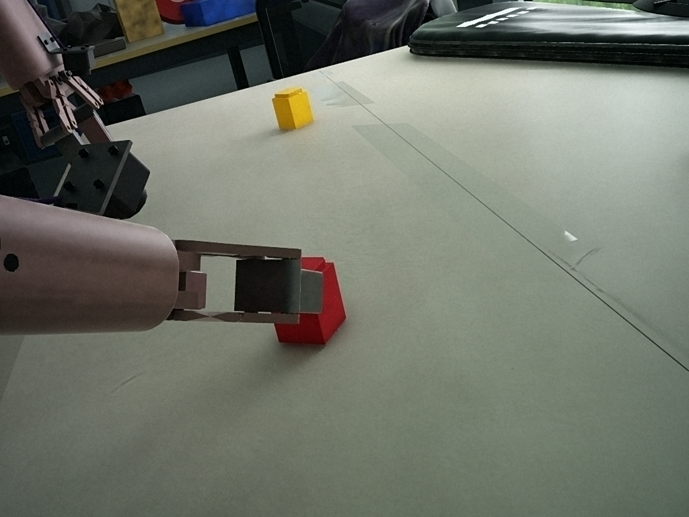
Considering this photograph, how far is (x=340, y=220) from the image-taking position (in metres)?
0.627

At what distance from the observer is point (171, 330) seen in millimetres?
512

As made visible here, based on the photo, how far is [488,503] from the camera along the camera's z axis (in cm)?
30.8

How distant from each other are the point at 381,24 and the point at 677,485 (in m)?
1.412

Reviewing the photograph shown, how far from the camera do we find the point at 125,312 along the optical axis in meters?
0.263

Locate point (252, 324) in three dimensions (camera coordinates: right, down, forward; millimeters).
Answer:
(-59, 43, 494)

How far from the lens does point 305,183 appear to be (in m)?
0.735

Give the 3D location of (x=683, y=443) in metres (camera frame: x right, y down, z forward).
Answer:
(0.139, 0.076, 0.314)

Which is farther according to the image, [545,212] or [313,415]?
[545,212]

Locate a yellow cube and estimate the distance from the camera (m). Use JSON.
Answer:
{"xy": [297, 104], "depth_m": 0.931}

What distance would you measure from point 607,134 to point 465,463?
42.9cm

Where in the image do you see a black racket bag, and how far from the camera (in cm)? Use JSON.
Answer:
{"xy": [662, 41], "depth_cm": 81.0}

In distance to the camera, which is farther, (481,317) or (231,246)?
(481,317)

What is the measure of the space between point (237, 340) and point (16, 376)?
0.500 ft

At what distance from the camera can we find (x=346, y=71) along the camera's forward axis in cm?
120.1

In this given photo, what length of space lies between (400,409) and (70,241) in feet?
0.645

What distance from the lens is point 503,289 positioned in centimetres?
46.3

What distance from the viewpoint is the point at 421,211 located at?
23.81 inches
